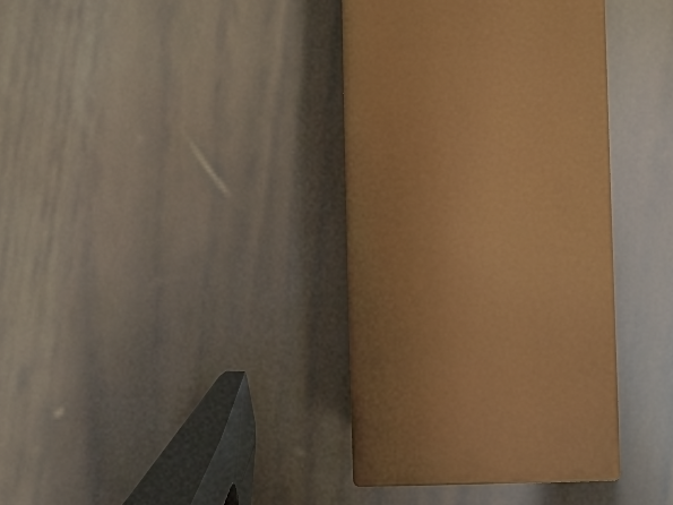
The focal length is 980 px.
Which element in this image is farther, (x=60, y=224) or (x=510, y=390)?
(x=60, y=224)

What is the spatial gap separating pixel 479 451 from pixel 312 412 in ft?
0.20

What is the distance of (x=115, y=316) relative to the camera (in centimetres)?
19.9

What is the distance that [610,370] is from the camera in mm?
138

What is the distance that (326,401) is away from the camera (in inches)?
7.67

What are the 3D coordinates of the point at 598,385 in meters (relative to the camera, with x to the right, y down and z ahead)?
(0.038, 0.019, 0.138)

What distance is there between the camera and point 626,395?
19.0 centimetres

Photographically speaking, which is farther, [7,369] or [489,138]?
[7,369]

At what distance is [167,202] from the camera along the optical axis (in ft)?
0.65

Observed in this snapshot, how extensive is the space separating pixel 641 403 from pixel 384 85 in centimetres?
8.9

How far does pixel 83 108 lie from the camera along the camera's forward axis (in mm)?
201

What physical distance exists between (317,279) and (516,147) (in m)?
0.07

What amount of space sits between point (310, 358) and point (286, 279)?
1.6 centimetres

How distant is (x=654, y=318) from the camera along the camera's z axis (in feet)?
0.62

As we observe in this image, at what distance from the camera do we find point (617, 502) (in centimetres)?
18.9

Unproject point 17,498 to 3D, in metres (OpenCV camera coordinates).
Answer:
(-0.062, 0.048, 0.199)

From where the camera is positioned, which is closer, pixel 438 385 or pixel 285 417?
pixel 438 385
